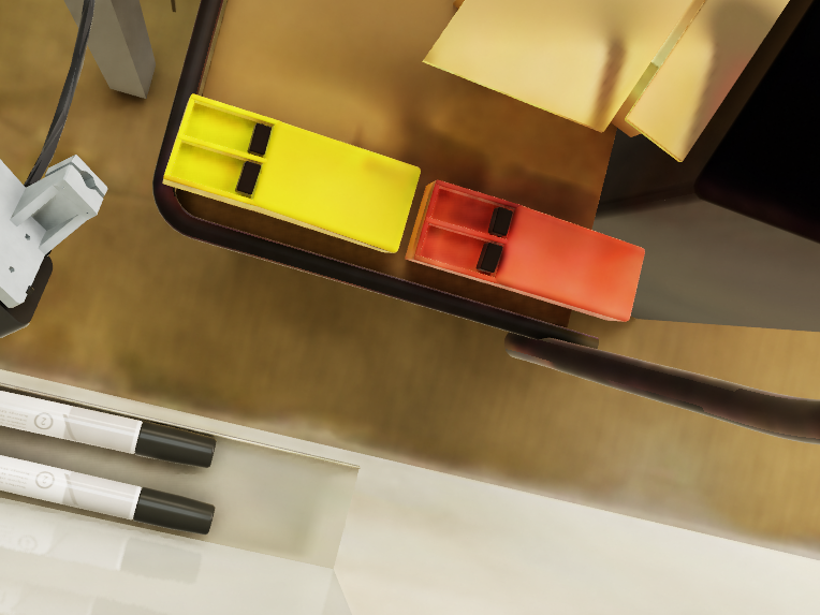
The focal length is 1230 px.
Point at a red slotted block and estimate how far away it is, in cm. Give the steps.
Pixel: (444, 242)
Endpoints: (416, 217), (637, 284)
Span in pixels = sqrt((637 - 416)**2 + (284 - 217)**2) = 231 px
Real span ~ 13.9 cm
Depth = focal length * real span / span in pixels = 1230 * 13.9 / 231 = 74.0 cm
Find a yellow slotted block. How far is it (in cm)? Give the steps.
Pixel: (220, 167)
Endpoints: (176, 138), (408, 210)
Span in pixels = sqrt((408 - 176)**2 + (210 - 138)**2) = 243 px
Real span ~ 13.6 cm
Depth = focal length * real span / span in pixels = 1230 * 13.6 / 243 = 68.8 cm
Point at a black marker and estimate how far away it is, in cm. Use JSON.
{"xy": [71, 491], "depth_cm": 62.6}
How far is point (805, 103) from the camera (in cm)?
68.2
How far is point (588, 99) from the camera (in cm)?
63.7
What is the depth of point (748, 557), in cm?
141.6
